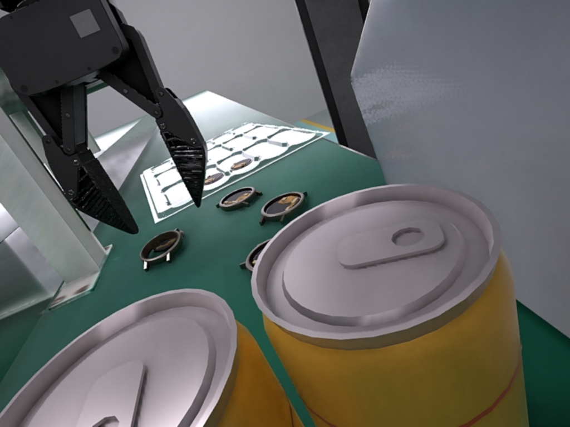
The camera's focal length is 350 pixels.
In terms of depth, which comes first from the camera: the yellow drink can seen at (421, 286) or the metal ring seen at (146, 250)?
A. the metal ring
B. the yellow drink can
B
In terms of depth, which comes first from the camera: the clear plastic tray seen at (277, 140) or the surface at (209, 104)?
A. the surface at (209, 104)
B. the clear plastic tray seen at (277, 140)
B
In terms of depth, which comes first from the camera: the surface at (479, 209) or the surface at (328, 36)?
A. the surface at (479, 209)
B. the surface at (328, 36)
A
